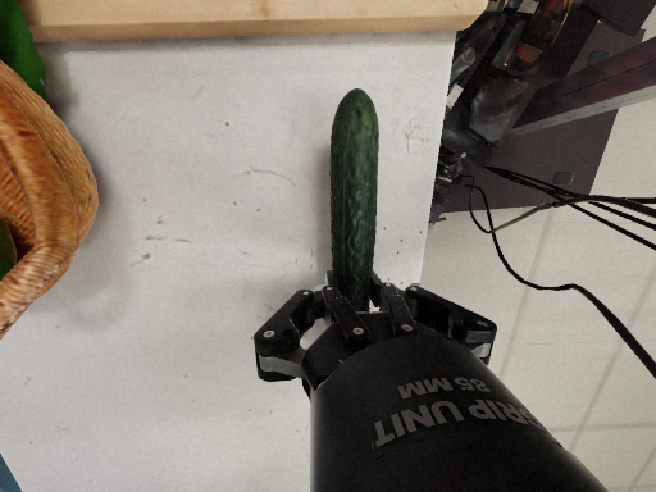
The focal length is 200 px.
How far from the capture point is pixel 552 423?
3.911 ft

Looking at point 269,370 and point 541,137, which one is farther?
point 541,137

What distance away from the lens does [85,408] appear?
28.7cm

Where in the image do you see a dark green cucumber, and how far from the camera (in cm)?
[359,127], 14.5 cm

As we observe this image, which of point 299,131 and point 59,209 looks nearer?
point 59,209

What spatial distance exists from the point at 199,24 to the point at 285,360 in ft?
0.88

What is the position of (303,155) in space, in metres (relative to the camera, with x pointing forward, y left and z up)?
(0.218, 0.027, 0.096)

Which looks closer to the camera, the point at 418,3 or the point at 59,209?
the point at 59,209

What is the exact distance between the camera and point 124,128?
0.663 feet

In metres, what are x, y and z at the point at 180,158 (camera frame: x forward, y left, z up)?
(0.212, 0.153, 0.091)

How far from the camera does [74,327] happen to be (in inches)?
10.02

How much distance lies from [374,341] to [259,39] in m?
0.27

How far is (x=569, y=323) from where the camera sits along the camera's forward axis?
1005 millimetres

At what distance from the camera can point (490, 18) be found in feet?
1.88

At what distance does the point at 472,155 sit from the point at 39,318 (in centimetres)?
88.2

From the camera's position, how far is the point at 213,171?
217 mm

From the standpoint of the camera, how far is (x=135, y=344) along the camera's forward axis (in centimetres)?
26.6

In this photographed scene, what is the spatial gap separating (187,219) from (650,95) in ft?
2.59
